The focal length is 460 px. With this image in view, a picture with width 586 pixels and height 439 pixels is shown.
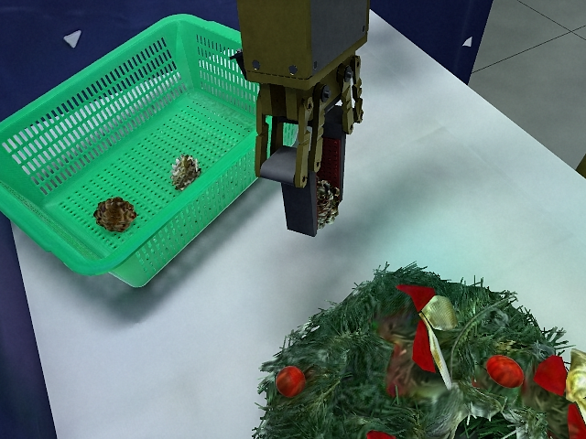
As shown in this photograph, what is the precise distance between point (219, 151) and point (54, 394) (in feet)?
1.106

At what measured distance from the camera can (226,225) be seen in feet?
1.764

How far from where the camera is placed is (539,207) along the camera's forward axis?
1.720 ft

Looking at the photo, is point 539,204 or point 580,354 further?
point 539,204

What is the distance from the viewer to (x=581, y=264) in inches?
18.79

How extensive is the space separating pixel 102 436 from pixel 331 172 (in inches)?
12.24

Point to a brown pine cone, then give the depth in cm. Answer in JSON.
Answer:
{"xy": [111, 219], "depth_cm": 52.6}

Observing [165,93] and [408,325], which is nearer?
[408,325]

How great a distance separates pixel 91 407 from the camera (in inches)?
16.62

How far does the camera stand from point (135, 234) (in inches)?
16.01

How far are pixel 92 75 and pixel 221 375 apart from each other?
1.299ft

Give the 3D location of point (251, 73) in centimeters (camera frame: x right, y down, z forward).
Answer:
(-2.3, -8.2, 25.7)

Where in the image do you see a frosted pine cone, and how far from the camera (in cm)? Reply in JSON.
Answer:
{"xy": [188, 176], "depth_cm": 55.5}

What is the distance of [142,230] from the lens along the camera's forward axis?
40.9 centimetres

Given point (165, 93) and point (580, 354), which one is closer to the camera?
point (580, 354)

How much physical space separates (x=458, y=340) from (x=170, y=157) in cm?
41.8

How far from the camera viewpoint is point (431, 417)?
0.350 m

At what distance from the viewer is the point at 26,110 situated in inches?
20.67

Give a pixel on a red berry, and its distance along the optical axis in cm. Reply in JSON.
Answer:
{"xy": [511, 379], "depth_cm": 34.7}

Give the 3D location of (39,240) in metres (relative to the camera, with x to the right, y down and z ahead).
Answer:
(-0.229, 0.019, 0.411)
